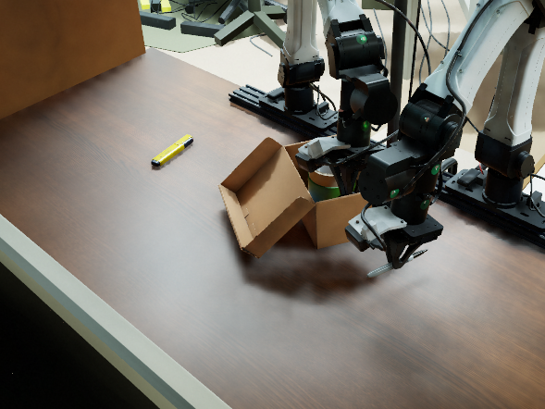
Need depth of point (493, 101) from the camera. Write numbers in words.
one thousand one hundred twenty-eight millimetres
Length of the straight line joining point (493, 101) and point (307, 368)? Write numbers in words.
five hundred fourteen millimetres
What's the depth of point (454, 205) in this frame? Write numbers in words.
one thousand two hundred ninety-eight millimetres
